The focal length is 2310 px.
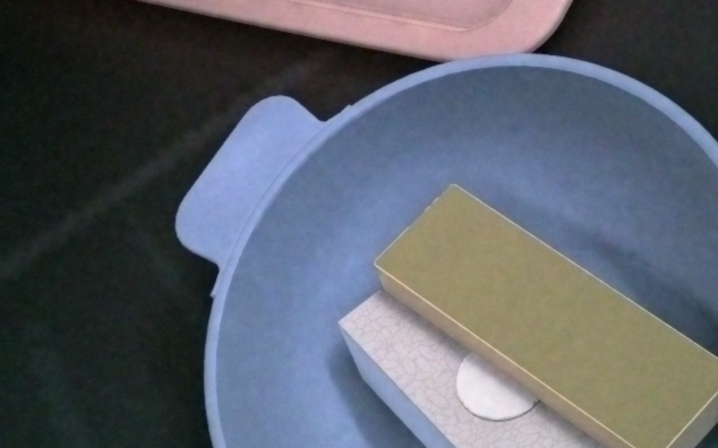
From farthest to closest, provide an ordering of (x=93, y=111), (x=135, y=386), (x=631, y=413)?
(x=93, y=111) → (x=135, y=386) → (x=631, y=413)

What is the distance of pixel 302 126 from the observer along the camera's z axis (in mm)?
484

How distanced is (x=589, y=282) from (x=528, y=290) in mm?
12

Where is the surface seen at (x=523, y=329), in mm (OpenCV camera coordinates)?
(33, 21, 460)

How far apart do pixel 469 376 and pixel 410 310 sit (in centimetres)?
2.2

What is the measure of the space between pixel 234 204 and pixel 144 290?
3.01 inches

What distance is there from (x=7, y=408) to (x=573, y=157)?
15.8 cm

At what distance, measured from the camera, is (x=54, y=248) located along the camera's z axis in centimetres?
57.0

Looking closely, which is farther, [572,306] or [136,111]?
[136,111]

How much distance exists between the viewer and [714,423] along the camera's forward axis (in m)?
0.448

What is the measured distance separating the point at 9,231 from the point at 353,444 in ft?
0.414

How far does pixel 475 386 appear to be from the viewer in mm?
466

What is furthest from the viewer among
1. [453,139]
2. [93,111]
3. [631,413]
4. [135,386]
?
[93,111]

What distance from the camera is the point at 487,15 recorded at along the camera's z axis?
537 millimetres

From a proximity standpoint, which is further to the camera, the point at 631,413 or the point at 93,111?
the point at 93,111

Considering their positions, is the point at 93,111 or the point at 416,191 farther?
the point at 93,111

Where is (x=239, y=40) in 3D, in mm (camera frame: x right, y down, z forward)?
(-29, -45, 569)

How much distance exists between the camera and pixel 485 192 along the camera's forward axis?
501 millimetres

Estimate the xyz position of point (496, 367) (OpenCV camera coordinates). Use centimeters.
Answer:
(2.8, 2.9, 46.6)

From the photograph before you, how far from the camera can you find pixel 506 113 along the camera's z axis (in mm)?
484

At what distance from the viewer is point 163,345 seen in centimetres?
54.5

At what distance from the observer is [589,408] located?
0.447 metres

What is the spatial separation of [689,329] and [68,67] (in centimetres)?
18.8
